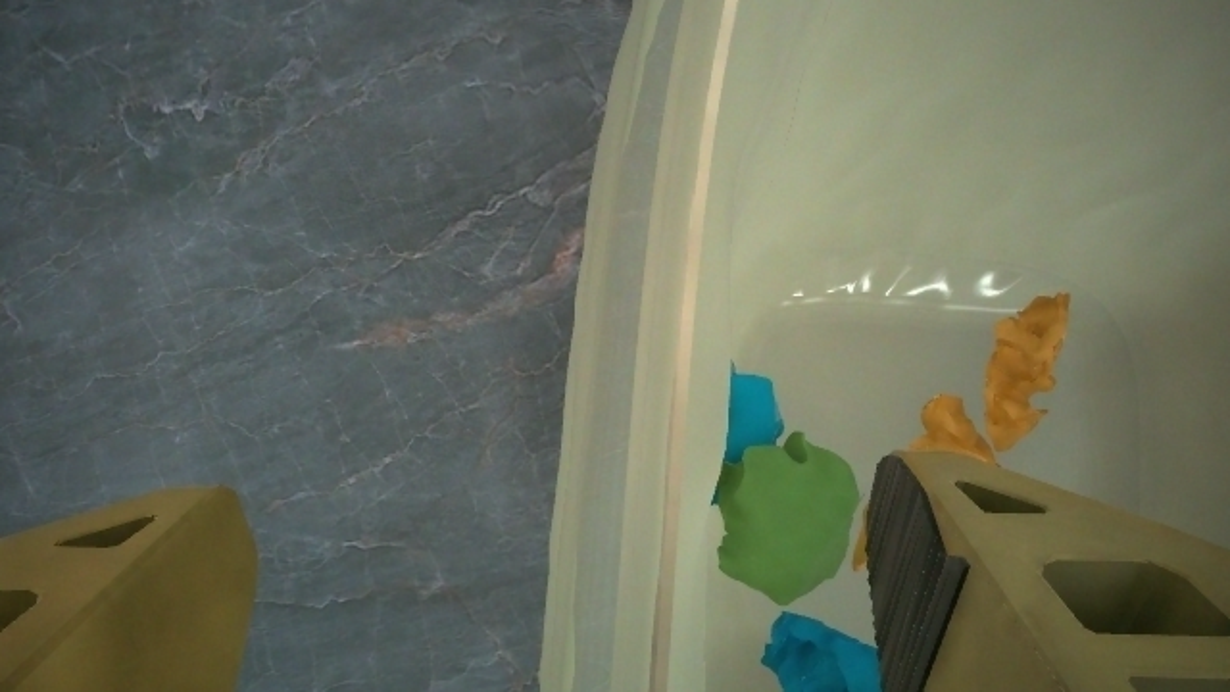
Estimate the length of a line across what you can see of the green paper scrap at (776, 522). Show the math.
True size ≈ 5.3 cm
Edges: (743, 582), (819, 448)
Size in pixels = sqrt((819 - 743)^2 + (582 - 448)^2) = 154 px
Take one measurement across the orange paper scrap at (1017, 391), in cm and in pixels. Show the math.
True size ≈ 6.2 cm
Edges: (1006, 451), (1036, 296)
Size in pixels = sqrt((1036 - 1006)^2 + (451 - 296)^2) = 158 px
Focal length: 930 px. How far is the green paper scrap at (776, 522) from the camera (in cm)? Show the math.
Distance = focal length * true size / size in pixels = 930 * 5.3 / 154 = 32.0 cm
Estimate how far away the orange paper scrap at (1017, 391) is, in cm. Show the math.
Distance = focal length * true size / size in pixels = 930 * 6.2 / 158 = 36.5 cm
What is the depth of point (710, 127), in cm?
7.8
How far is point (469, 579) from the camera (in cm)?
36.7
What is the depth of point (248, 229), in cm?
37.8
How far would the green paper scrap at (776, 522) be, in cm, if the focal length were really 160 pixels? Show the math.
Distance = focal length * true size / size in pixels = 160 * 5.3 / 154 = 5.5 cm
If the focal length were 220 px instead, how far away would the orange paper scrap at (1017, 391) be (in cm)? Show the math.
Distance = focal length * true size / size in pixels = 220 * 6.2 / 158 = 8.6 cm
